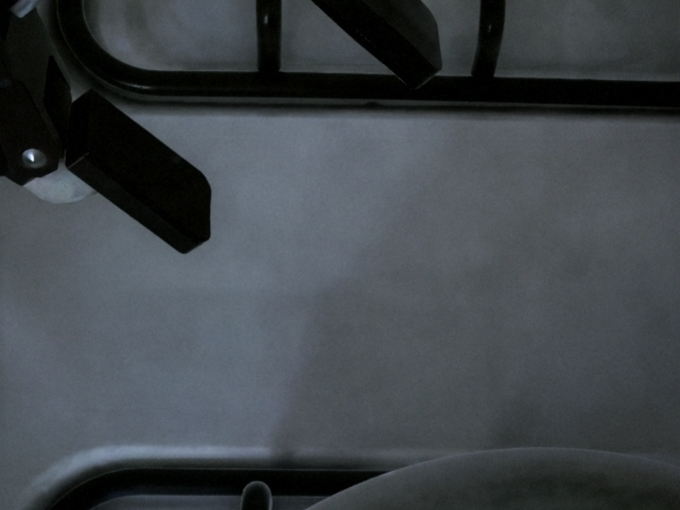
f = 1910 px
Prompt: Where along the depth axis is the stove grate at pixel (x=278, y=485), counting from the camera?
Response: 47.0 cm

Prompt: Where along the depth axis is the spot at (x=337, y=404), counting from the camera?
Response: 47.9 cm

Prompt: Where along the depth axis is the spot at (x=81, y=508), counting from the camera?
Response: 46.7 cm

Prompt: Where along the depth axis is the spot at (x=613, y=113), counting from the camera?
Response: 51.2 cm

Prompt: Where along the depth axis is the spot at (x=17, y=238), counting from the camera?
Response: 49.2 cm

